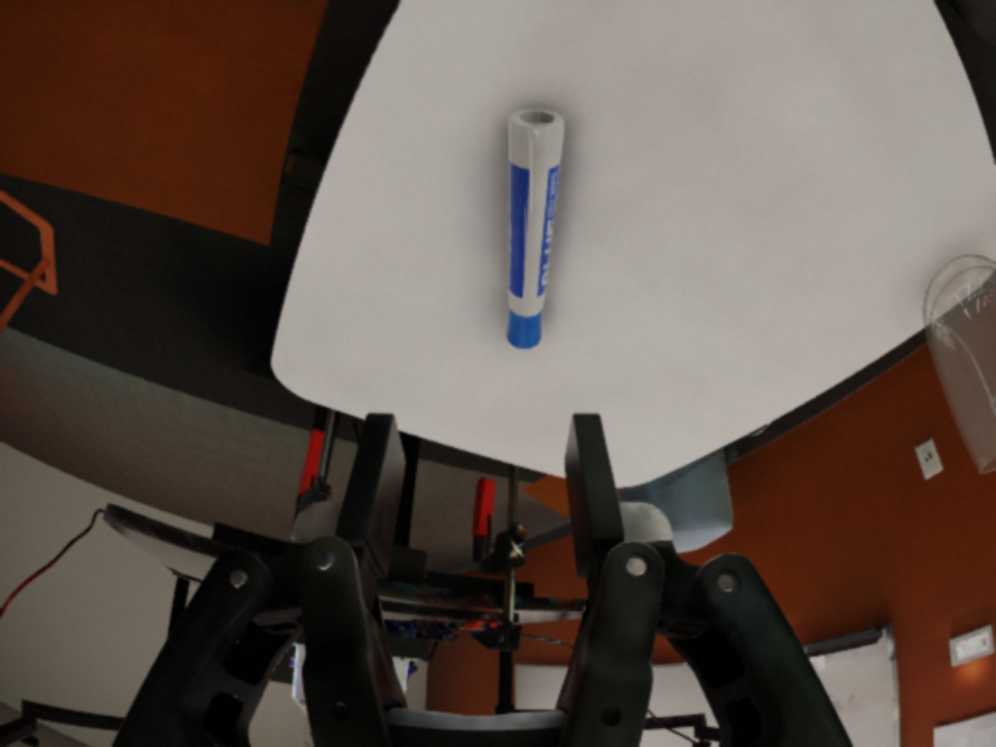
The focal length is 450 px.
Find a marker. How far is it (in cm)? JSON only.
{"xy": [536, 218], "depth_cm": 15.7}
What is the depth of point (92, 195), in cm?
74.4
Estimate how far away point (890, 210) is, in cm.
14.8
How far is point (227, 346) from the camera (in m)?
1.27
